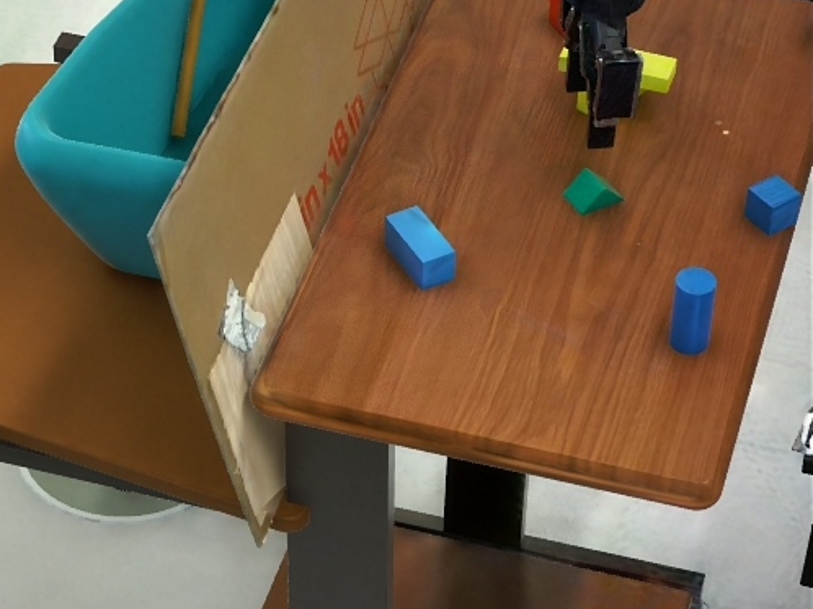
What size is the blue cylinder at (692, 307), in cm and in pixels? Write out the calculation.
Real size: about 6.7 cm
Opposite edges: (687, 354), (697, 267)
Apparent size = sqrt((697 - 687)^2 + (354 - 267)^2) = 88 px
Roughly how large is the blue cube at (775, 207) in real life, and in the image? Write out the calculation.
Real size: about 4.7 cm
Opposite edges: (749, 186), (795, 223)
Apparent size = sqrt((795 - 749)^2 + (223 - 186)^2) = 59 px
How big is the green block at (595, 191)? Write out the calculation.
Real size: about 3.4 cm
Opposite edges: (577, 210), (606, 181)
Apparent size = sqrt((606 - 577)^2 + (210 - 181)^2) = 41 px
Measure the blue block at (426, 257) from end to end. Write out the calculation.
Real size: about 6.9 cm
Opposite edges: (391, 214), (447, 282)
Apparent size = sqrt((447 - 391)^2 + (282 - 214)^2) = 88 px
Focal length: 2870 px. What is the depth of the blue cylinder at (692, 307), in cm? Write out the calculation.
Distance from the camera = focal length * real size / apparent size = 2870 * 6.7 / 88 = 218.5 cm
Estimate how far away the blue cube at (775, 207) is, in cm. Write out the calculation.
Distance from the camera = focal length * real size / apparent size = 2870 * 4.7 / 59 = 228.6 cm
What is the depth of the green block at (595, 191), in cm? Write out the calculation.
Distance from the camera = focal length * real size / apparent size = 2870 * 3.4 / 41 = 238.0 cm
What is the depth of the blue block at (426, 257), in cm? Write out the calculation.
Distance from the camera = focal length * real size / apparent size = 2870 * 6.9 / 88 = 225.0 cm
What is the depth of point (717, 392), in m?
2.087
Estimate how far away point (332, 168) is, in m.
2.285
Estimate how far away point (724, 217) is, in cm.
223.1
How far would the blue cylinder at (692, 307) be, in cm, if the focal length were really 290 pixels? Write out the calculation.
Distance from the camera = focal length * real size / apparent size = 290 * 6.7 / 88 = 22.1 cm
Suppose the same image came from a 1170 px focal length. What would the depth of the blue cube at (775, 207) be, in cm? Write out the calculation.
Distance from the camera = focal length * real size / apparent size = 1170 * 4.7 / 59 = 93.2 cm
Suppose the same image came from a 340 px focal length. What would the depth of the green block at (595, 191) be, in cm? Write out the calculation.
Distance from the camera = focal length * real size / apparent size = 340 * 3.4 / 41 = 28.2 cm
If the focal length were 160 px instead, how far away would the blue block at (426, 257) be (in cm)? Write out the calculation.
Distance from the camera = focal length * real size / apparent size = 160 * 6.9 / 88 = 12.5 cm
